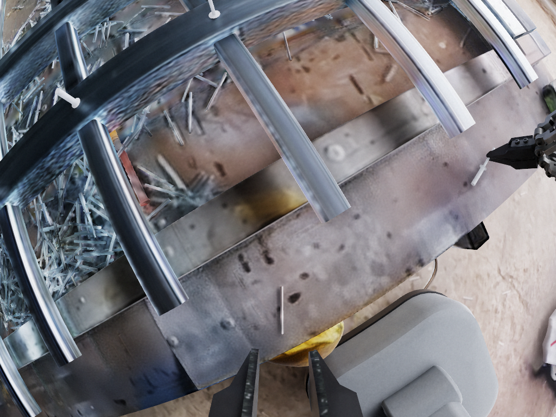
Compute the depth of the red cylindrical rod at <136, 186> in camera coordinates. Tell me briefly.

About 245 millimetres.

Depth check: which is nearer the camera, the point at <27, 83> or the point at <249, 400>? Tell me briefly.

The point at <249, 400> is closest.

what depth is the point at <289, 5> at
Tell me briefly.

Maybe 185 millimetres.

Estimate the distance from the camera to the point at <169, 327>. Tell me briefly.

The camera is 241 millimetres from the point at <169, 327>.

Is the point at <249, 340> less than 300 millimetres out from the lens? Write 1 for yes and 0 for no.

1

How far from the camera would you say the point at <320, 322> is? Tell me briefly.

241 millimetres, roughly.

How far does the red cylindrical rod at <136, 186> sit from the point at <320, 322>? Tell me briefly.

My estimate is 210 millimetres.

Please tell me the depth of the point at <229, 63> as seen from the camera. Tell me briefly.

It's roughly 185 millimetres from the lens.

